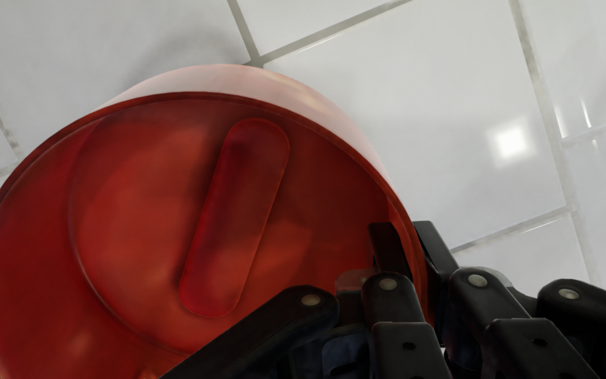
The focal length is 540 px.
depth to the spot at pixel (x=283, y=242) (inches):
8
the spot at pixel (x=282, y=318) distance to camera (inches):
4
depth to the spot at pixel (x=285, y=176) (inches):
8
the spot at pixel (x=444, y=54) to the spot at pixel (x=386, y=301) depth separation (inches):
4
